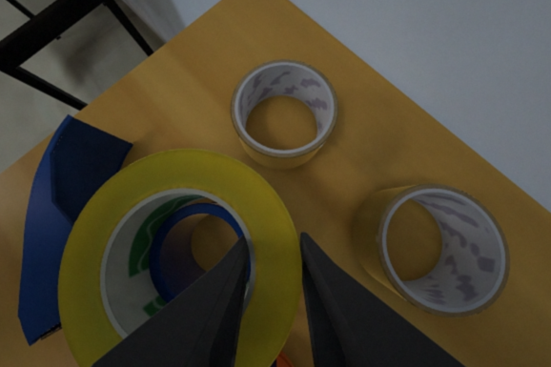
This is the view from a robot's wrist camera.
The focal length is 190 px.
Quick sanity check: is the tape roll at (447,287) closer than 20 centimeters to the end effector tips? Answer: yes
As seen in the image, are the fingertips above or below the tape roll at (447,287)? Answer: above
